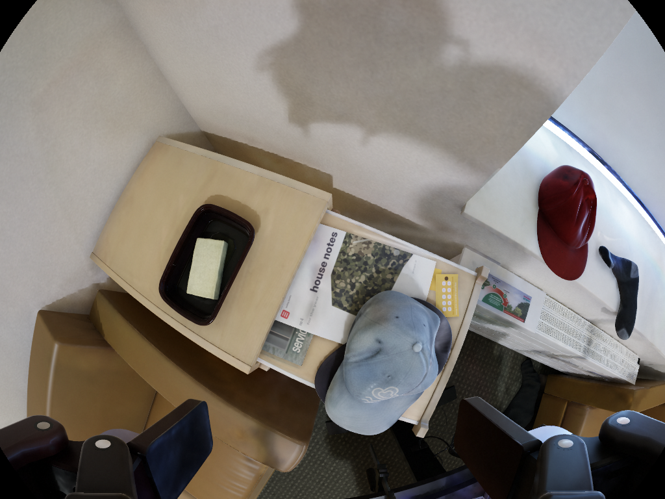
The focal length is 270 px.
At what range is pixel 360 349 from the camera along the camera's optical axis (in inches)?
16.39

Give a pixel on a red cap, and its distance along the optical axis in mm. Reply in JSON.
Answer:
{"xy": [559, 251], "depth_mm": 428}

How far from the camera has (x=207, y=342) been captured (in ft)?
1.533

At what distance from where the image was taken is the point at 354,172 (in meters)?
0.590

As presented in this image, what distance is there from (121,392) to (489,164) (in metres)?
1.072

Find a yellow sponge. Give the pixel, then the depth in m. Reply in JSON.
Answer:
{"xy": [208, 281], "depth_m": 0.472}

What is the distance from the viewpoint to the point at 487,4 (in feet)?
0.464

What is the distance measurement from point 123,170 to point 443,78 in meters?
0.739

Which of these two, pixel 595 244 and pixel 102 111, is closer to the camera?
pixel 102 111

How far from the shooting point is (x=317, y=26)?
10.17 inches

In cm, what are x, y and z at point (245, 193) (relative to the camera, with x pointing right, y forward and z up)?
(-18.5, 54.1, 11.9)

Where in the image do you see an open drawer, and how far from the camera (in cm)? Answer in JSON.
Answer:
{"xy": [473, 290], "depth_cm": 51.1}

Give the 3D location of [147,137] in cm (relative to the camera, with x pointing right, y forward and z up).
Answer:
(-50.2, 55.6, 30.3)

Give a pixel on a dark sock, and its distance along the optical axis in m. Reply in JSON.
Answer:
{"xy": [623, 275], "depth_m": 0.401}

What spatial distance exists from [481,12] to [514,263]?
0.590m

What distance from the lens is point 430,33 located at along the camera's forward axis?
20.8cm

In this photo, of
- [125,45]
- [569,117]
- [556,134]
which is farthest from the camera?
[556,134]

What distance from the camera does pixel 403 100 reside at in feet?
1.068

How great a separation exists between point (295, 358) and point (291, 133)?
47.7 cm

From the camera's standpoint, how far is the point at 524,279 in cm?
61.2

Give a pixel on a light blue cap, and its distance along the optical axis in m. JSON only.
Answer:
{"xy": [393, 371], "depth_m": 0.383}

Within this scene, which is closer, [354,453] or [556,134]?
[556,134]

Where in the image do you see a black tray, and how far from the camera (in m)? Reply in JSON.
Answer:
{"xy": [197, 307], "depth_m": 0.486}
